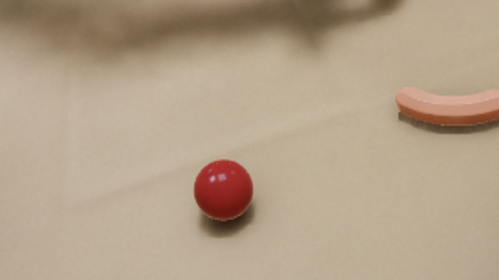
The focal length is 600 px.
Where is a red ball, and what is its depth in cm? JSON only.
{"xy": [216, 190], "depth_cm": 32.6}
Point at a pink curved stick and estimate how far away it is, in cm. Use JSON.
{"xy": [466, 104], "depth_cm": 34.9}
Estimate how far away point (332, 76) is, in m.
0.431
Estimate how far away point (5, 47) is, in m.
0.606
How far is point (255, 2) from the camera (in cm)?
54.8
